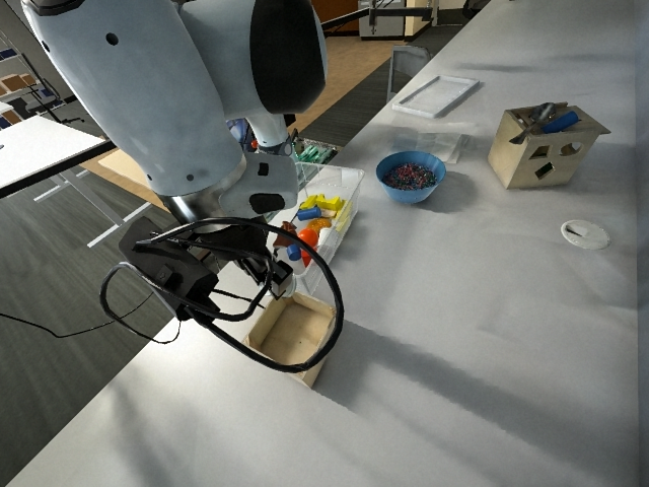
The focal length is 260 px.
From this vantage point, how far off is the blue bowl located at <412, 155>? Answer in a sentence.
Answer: It's roughly 0.732 metres from the lens.
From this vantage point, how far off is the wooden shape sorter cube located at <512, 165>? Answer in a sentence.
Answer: It's roughly 0.632 metres from the lens.
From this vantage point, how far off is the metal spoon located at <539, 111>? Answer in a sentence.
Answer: It's roughly 0.624 metres from the lens.
